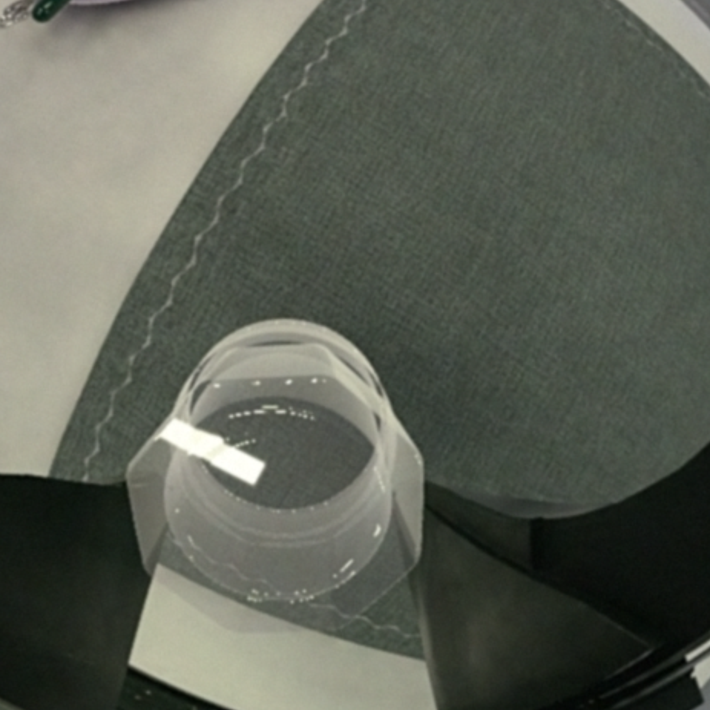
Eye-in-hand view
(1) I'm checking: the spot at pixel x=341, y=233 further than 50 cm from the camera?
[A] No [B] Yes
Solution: [A] No
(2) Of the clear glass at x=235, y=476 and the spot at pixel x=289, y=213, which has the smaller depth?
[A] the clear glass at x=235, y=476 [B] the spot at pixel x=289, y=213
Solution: [A] the clear glass at x=235, y=476
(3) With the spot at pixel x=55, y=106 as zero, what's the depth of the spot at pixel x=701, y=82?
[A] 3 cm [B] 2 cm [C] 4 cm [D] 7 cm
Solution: [C] 4 cm
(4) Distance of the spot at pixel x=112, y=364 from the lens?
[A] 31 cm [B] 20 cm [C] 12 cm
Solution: [B] 20 cm
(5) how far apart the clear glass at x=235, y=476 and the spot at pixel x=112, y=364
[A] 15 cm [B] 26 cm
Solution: [A] 15 cm
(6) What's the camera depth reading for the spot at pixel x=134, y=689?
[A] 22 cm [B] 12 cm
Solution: [A] 22 cm
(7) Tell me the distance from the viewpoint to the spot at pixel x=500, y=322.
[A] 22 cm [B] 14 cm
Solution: [A] 22 cm
